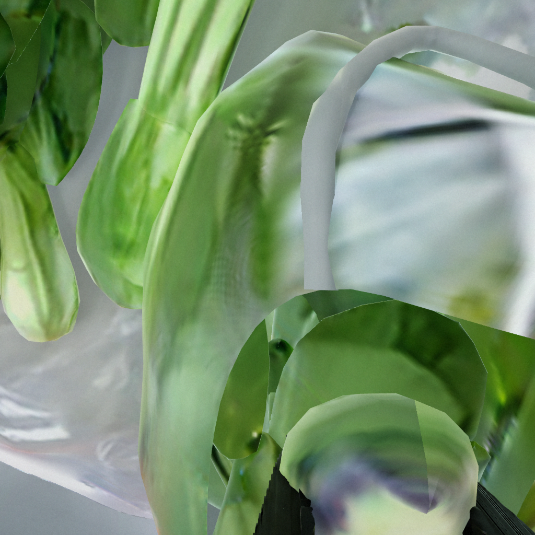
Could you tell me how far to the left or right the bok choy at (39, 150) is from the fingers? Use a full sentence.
Lining my fingers up with the bok choy at (39, 150) takes a sideways move of 4.9 inches to the left.

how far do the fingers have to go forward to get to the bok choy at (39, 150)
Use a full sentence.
The gripper's remaining advance to be level with the bok choy at (39, 150) is 6.4 inches.

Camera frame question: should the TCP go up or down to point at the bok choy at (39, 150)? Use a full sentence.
Pointing the TCP at the bok choy at (39, 150) means moving it in the image up.

